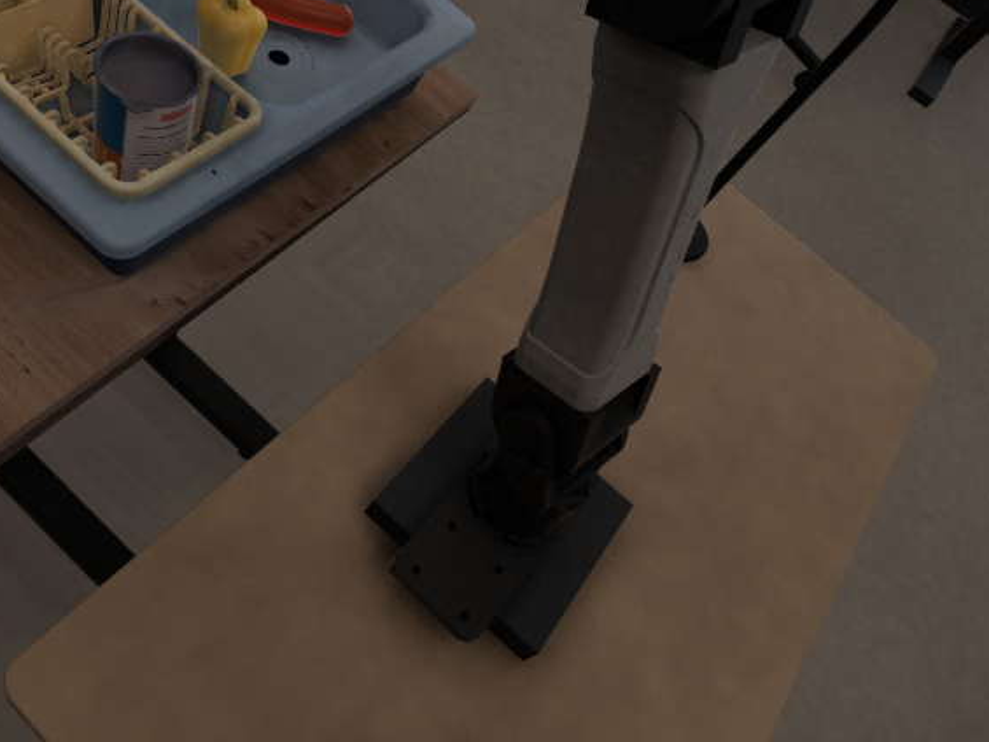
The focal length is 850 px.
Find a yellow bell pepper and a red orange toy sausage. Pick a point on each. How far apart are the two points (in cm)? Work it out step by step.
Yellow bell pepper: pixel (221, 35), depth ≈ 62.9 cm
Red orange toy sausage: pixel (305, 13), depth ≈ 71.5 cm
Offset across the image ≈ 7.2 cm
Depth offset = 71.5 − 62.9 = 8.6 cm
Total distance = √(offset across the image² + depth offset²) = √(7.2² + 8.6²) = 11.2 cm
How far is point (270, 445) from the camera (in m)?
0.581
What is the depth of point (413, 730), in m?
0.510
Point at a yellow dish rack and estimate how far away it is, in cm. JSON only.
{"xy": [27, 7], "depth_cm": 56.9}
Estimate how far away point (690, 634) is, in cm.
60.2
